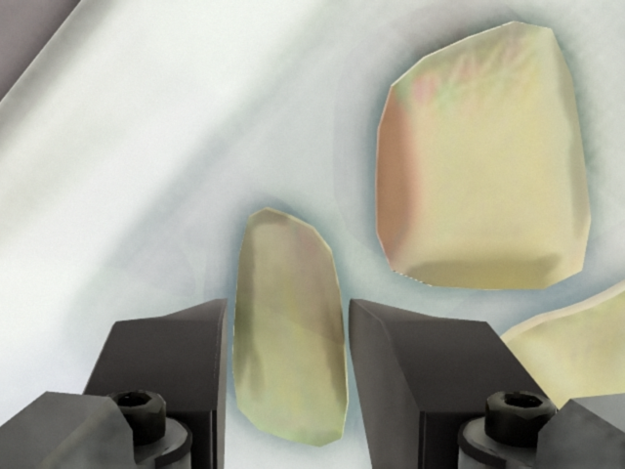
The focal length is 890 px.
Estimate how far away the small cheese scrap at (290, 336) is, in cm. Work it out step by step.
Actual size: about 3.5 cm
Edges: (290, 214), (290, 440)
Size in the image = 440 - 214 = 226 px
Depth = focal length * actual size / size in the image = 890 * 3.5 / 226 = 13.8 cm
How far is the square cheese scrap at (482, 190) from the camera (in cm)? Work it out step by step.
Actual size: about 3.7 cm
Edges: (479, 33), (484, 290)
Size in the image = sqrt((484 - 479)^2 + (290 - 33)^2) = 257 px
Depth = focal length * actual size / size in the image = 890 * 3.7 / 257 = 12.8 cm
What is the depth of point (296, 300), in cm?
13.6
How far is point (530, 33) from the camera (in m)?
0.128
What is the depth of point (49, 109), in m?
0.129
